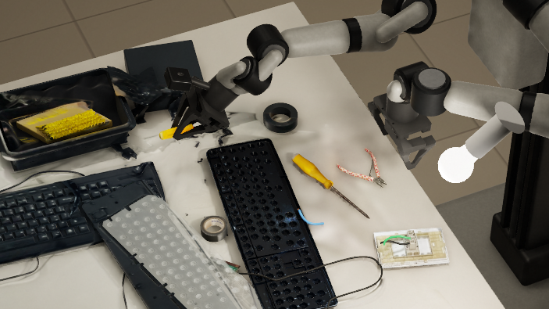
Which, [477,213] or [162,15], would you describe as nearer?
[477,213]

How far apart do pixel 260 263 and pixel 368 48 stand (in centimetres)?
44.6

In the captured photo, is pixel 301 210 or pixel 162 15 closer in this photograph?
pixel 301 210

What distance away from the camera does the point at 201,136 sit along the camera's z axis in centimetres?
312.9

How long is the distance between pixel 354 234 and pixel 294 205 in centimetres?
12.8

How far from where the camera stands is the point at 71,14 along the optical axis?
4527 millimetres

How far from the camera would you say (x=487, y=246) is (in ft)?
11.928

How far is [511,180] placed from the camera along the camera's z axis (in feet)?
11.326

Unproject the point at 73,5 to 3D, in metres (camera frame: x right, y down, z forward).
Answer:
(-0.560, -0.415, 4.556)

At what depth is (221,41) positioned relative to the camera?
10.897 ft

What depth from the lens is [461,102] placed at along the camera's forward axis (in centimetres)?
265.3

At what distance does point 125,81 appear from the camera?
10.335 feet

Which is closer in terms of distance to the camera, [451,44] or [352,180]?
[352,180]

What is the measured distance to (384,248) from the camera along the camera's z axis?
114.61 inches

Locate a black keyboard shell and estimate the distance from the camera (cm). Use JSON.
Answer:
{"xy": [259, 217], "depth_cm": 296.5}

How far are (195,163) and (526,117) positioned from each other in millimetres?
718

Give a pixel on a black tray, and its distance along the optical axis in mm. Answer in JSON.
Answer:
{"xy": [97, 98], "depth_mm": 3147}

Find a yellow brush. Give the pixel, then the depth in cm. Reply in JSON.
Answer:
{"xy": [81, 119], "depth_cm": 308.7}

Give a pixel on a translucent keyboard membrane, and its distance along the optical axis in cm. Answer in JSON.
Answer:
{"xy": [172, 256], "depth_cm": 288.5}

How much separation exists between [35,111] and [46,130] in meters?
0.081

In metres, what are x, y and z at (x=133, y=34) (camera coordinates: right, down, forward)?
(-0.386, -0.326, 4.466)
